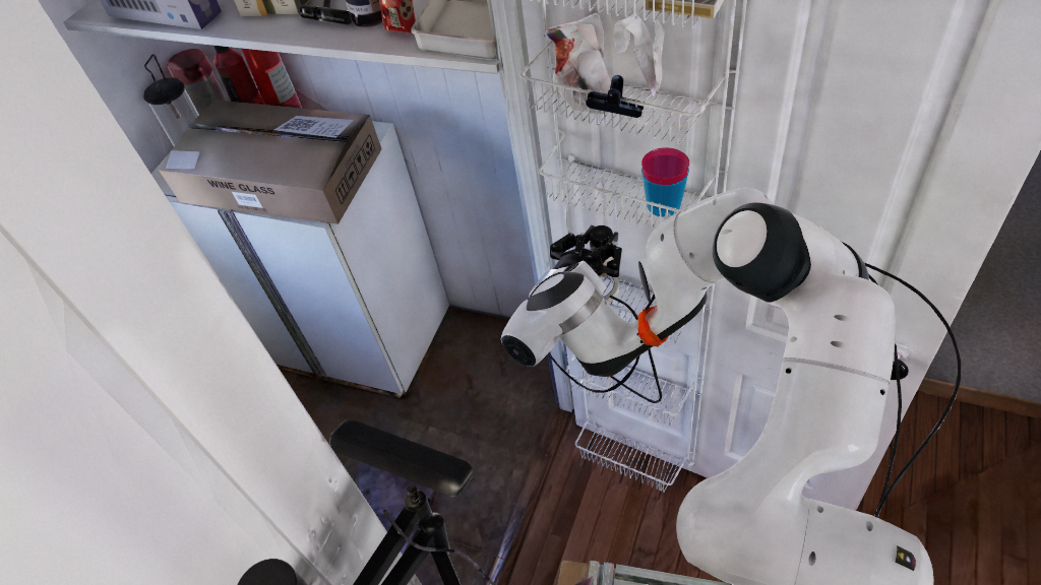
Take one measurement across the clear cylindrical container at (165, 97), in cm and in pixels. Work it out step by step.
Physical span ≈ 10.0 cm
Edges: (151, 107), (184, 86)
Span in pixels = √((184 − 151)² + (107 − 86)²) = 39 px
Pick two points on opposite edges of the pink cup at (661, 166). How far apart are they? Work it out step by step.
Physical span ≈ 7.6 cm
Edges: (642, 166), (689, 166)
Span in pixels = 689 − 642 = 47 px
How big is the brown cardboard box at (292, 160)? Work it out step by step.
Physical span ≈ 48.3 cm
Edges: (175, 145), (368, 171)
Span in pixels = √((368 − 175)² + (171 − 145)²) = 195 px
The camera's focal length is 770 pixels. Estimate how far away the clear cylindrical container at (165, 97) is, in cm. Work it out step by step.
Distance = focal length × physical span / span in pixels = 770 × 10.0 / 39 = 197.4 cm
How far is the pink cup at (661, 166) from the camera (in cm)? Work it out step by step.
Distance = focal length × physical span / span in pixels = 770 × 7.6 / 47 = 124.5 cm
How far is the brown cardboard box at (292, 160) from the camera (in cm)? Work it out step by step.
Distance = focal length × physical span / span in pixels = 770 × 48.3 / 195 = 190.7 cm
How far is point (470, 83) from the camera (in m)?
1.857
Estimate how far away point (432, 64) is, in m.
1.462
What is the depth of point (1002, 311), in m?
2.373
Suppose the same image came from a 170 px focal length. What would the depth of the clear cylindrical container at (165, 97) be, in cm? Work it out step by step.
Distance = focal length × physical span / span in pixels = 170 × 10.0 / 39 = 43.6 cm
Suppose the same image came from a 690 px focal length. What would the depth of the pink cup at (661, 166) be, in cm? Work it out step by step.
Distance = focal length × physical span / span in pixels = 690 × 7.6 / 47 = 111.6 cm
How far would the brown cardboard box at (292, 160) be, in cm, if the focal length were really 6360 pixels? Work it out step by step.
Distance = focal length × physical span / span in pixels = 6360 × 48.3 / 195 = 1575.3 cm
